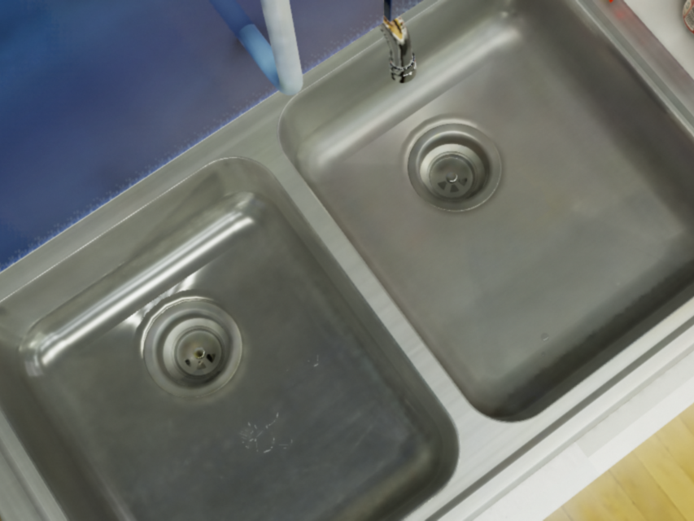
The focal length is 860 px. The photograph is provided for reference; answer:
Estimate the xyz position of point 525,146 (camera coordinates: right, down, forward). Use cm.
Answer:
(21.7, -13.8, 104.5)

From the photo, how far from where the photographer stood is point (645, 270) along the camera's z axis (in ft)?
3.280

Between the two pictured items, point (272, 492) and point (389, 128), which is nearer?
point (272, 492)

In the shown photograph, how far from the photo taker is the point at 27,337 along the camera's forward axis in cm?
97.2

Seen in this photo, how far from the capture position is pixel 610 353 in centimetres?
89.1

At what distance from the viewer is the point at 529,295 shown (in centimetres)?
99.9

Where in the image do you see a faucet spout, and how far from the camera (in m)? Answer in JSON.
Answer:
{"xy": [399, 49], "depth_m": 0.666}

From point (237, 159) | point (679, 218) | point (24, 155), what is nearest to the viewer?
point (24, 155)

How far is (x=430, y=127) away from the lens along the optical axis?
1.059m

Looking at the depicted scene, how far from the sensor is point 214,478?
3.154 feet

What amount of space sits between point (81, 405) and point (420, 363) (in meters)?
0.395

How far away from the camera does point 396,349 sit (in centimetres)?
88.3

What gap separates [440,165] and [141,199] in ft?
1.252

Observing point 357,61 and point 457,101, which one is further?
point 457,101

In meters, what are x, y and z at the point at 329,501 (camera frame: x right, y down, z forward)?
(-0.020, 0.264, 0.949)

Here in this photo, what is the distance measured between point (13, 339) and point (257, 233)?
0.961 feet

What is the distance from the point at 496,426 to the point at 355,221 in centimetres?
30.8

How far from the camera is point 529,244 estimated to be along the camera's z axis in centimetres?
101.5
